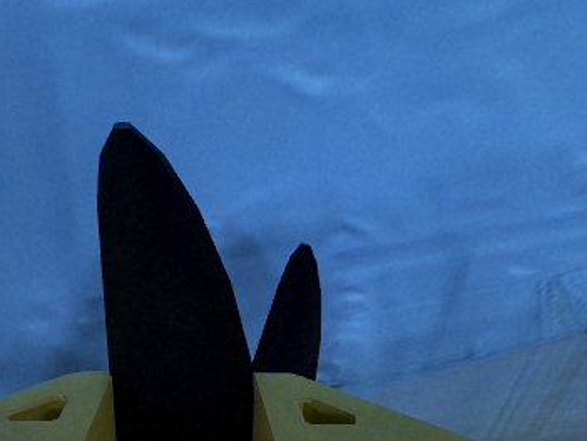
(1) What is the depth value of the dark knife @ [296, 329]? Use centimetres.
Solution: approx. 15.0 centimetres
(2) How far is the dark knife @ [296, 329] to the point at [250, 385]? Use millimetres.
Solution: approx. 64 millimetres
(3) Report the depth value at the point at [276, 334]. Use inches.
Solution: approx. 5.8 inches
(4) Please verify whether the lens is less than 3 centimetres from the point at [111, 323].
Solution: nope
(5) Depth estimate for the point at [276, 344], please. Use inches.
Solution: approx. 5.8 inches
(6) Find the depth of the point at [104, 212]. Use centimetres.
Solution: approx. 7.2 centimetres
